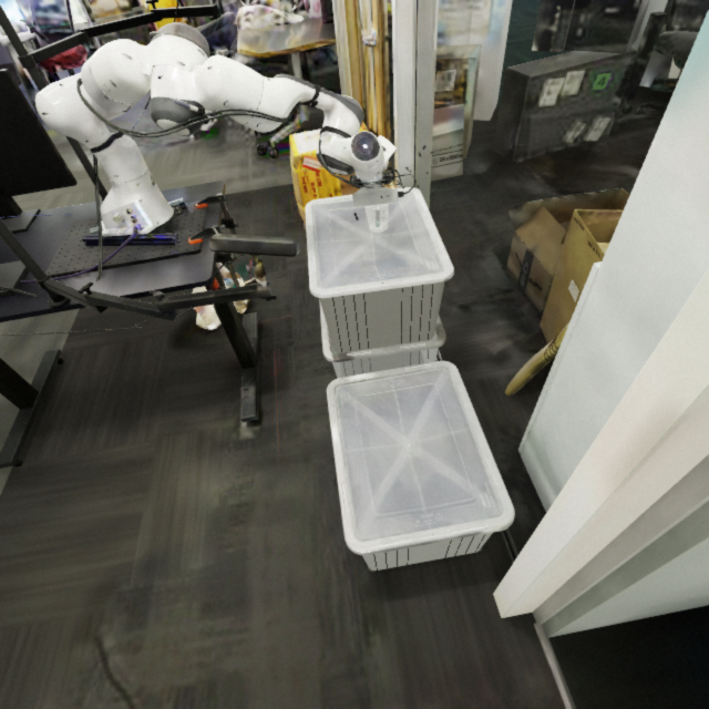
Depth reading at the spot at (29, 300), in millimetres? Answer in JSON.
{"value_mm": 1181}
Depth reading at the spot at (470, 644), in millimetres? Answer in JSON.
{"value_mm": 1181}
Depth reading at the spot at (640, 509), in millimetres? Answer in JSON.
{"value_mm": 630}
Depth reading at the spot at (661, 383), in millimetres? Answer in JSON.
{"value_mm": 438}
